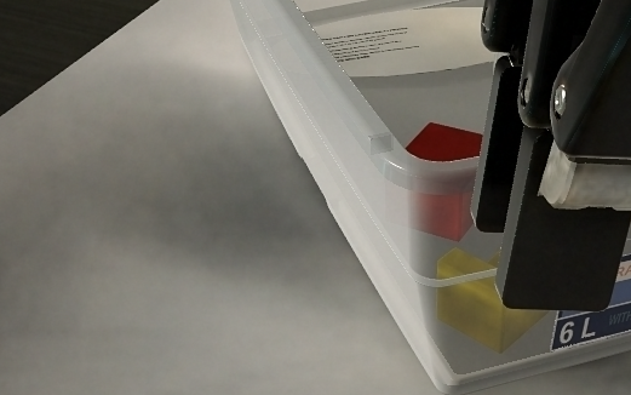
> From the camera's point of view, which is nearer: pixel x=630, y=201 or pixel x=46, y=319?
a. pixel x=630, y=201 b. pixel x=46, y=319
a
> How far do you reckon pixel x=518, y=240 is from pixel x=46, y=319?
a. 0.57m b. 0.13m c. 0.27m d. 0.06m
c
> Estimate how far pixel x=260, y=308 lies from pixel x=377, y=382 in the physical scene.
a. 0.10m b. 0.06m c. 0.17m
b
